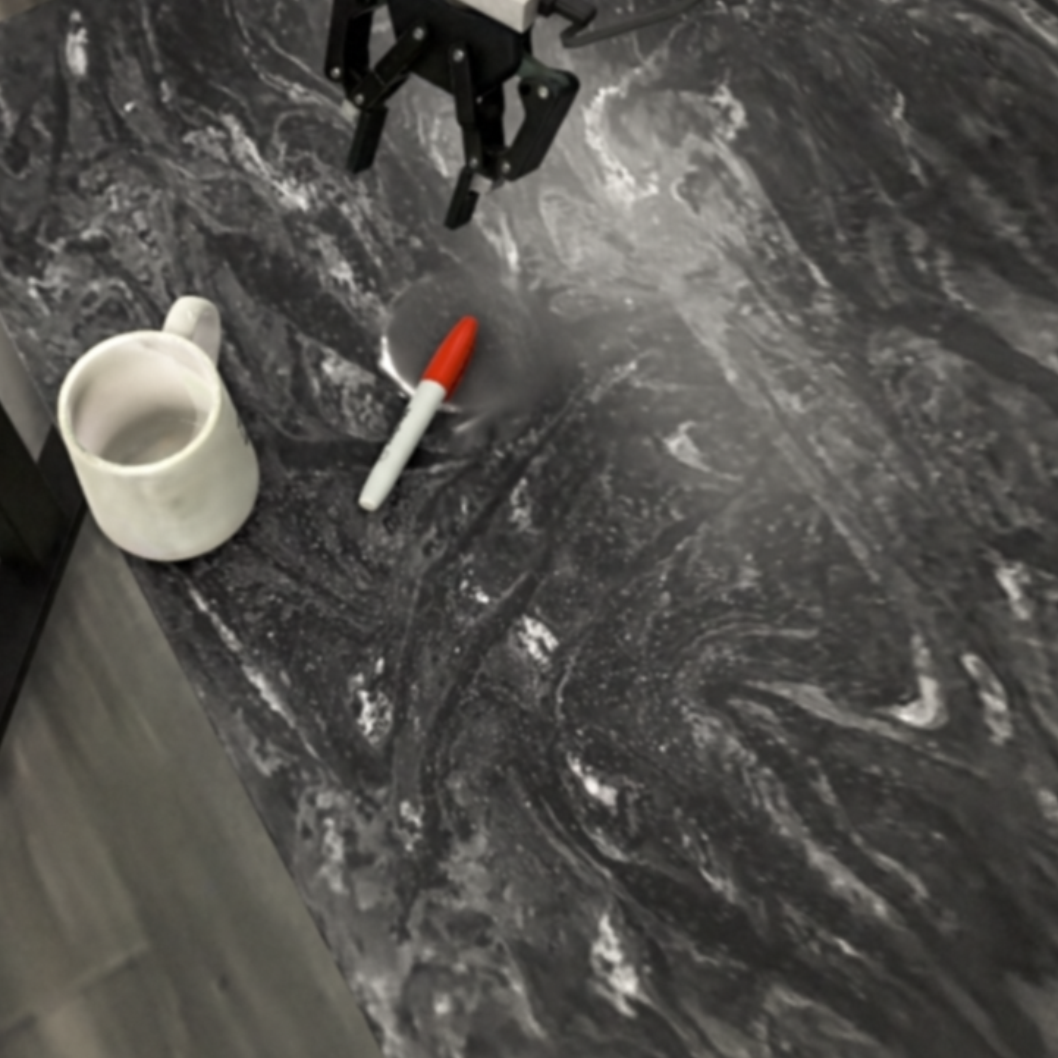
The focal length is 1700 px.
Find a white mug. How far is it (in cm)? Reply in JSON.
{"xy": [128, 398], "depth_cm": 98.4}
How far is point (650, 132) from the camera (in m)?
1.11
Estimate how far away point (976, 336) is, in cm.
103.4
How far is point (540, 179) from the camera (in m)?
1.09
